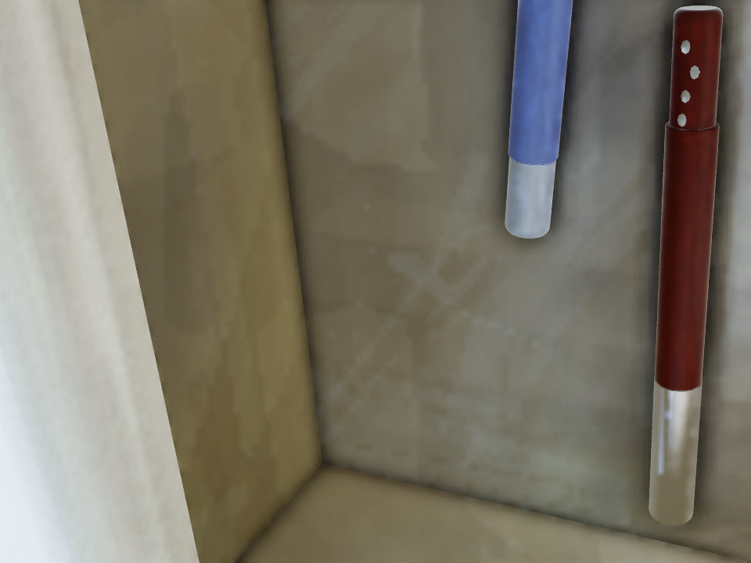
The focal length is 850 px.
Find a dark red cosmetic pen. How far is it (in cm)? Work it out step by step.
Position in the image: (673, 413)
Endpoints: (659, 264), (709, 266)
Size in pixels = √((709 - 659)² + (266 - 264)²) = 50 px
Real size ≈ 1.1 cm
Distance = focal length · real size / size in pixels = 850 · 1.1 / 50 = 18.7 cm
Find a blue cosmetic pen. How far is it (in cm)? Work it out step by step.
Position in the image: (536, 62)
Endpoints: (510, 116), (561, 120)
Size in pixels = √((561 - 510)² + (120 - 116)²) = 51 px
Real size ≈ 1.1 cm
Distance = focal length · real size / size in pixels = 850 · 1.1 / 51 = 18.3 cm
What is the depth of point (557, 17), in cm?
17.9
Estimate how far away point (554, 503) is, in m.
0.248
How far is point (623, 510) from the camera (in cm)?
24.0
